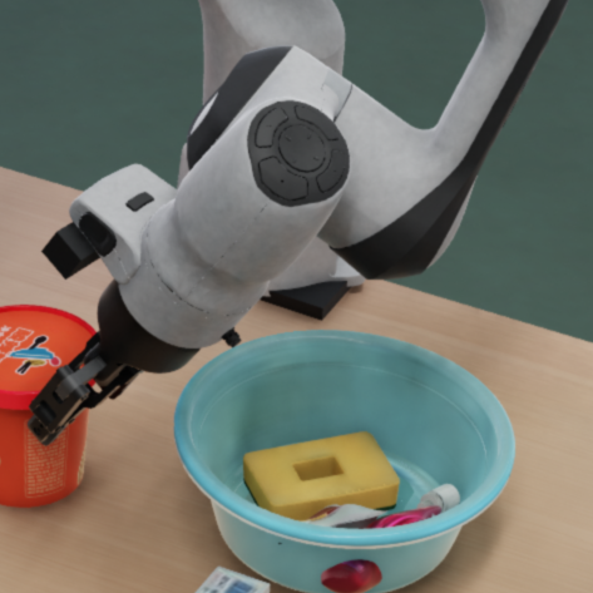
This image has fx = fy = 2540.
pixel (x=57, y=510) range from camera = 1.84 meters
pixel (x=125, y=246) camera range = 1.64 meters
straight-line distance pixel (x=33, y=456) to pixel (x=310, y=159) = 0.38 meters
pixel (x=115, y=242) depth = 1.65 meters
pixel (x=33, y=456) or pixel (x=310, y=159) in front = pixel (x=310, y=159)
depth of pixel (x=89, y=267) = 2.10 meters
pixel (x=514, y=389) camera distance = 2.00 meters
